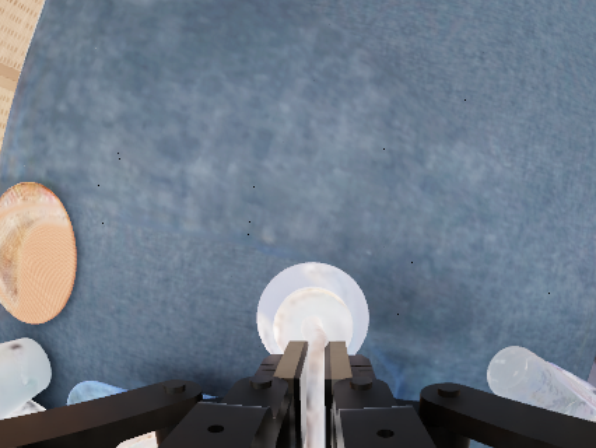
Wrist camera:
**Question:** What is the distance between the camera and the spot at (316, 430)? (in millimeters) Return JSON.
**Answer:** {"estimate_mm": 98}

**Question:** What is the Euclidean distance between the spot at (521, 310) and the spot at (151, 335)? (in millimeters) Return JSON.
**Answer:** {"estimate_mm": 361}

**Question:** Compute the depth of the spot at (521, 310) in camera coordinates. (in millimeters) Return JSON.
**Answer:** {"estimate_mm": 321}

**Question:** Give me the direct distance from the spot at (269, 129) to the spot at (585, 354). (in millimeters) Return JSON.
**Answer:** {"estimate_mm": 396}

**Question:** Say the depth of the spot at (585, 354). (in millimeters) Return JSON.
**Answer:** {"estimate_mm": 312}

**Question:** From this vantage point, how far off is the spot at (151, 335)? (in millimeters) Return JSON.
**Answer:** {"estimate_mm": 355}

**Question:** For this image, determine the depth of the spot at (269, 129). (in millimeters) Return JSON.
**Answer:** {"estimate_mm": 345}

